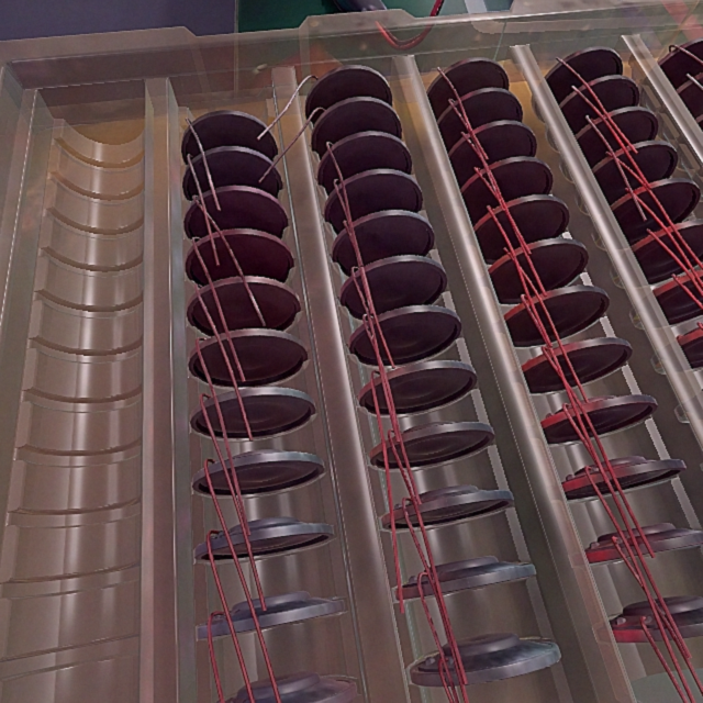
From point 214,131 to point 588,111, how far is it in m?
0.166

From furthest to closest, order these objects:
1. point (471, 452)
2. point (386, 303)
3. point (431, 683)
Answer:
point (386, 303)
point (471, 452)
point (431, 683)

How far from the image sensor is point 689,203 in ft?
0.675

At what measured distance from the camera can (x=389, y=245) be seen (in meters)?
0.194

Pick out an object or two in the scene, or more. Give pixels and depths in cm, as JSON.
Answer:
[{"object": "tray speaker", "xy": [288, 538], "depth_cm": 14.7}]

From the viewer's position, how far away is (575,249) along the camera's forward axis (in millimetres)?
184

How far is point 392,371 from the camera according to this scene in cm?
15.5

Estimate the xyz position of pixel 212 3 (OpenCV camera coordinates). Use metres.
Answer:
(-0.444, -1.110, 1.613)

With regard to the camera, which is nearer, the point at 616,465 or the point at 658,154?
the point at 616,465

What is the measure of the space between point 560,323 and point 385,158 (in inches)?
3.81

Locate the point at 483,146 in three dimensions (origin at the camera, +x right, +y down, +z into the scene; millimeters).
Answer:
(56, -86, 212)

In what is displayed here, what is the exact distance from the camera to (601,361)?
0.579 ft

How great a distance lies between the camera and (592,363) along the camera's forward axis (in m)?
0.177

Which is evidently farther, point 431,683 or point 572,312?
point 572,312

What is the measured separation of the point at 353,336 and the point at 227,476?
0.063 metres

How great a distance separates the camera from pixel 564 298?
0.171 meters

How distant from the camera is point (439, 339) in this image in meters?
0.184

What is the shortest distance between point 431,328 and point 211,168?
0.349ft
